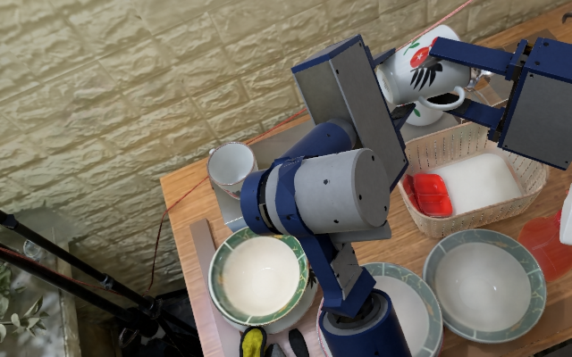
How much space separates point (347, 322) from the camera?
355 mm

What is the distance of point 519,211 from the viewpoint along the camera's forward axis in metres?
0.79

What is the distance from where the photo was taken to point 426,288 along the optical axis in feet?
2.34

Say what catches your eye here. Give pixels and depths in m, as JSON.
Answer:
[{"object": "black stand", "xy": [159, 315], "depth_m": 1.205}, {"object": "green leafy plant", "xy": [38, 304], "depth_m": 0.812}, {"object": "red sauce dish", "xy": [433, 205], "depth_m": 0.853}]

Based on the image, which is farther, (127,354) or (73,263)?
(127,354)

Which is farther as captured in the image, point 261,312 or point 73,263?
point 73,263

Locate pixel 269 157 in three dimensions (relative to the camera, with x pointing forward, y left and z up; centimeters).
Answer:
(88.0, 3.1, 3.9)

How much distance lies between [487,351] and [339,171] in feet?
1.90

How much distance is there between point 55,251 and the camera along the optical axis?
868 mm

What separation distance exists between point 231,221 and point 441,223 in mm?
352

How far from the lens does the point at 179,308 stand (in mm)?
1618

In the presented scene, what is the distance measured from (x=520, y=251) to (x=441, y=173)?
0.687ft

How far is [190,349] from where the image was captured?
56.26 inches

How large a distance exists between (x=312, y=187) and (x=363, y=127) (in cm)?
17.0

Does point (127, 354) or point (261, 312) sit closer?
point (261, 312)

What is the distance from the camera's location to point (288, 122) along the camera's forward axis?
3.348 feet

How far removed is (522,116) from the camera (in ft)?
1.75

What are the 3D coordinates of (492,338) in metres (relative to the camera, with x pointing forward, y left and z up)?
(0.683, -0.298, -0.231)
